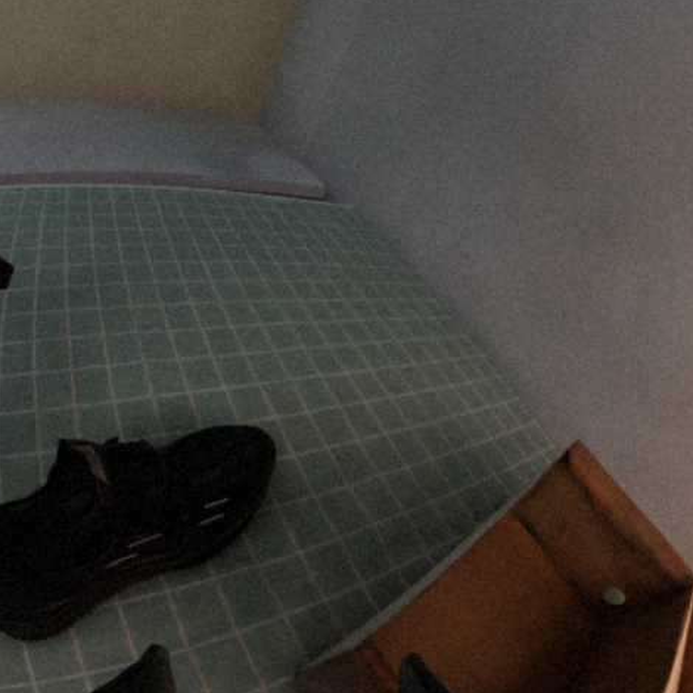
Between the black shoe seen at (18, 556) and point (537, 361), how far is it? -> 677 millimeters
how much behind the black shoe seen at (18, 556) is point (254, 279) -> 399 millimeters
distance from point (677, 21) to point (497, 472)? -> 676 millimeters
